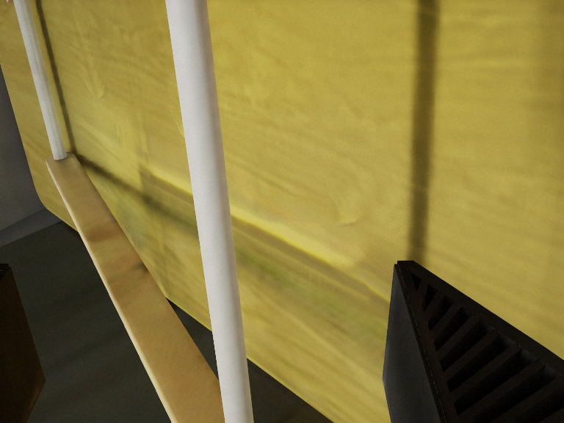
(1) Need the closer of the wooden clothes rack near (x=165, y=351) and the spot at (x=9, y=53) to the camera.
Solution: I'd say the wooden clothes rack near (x=165, y=351).
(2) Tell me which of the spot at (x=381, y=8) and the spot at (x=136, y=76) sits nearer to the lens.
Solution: Going with the spot at (x=381, y=8).
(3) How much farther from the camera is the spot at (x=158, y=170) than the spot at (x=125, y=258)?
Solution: Estimated 64 millimeters.
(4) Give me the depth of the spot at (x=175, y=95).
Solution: Around 412 millimeters.
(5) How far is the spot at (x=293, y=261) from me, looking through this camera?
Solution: Maybe 375 millimeters.
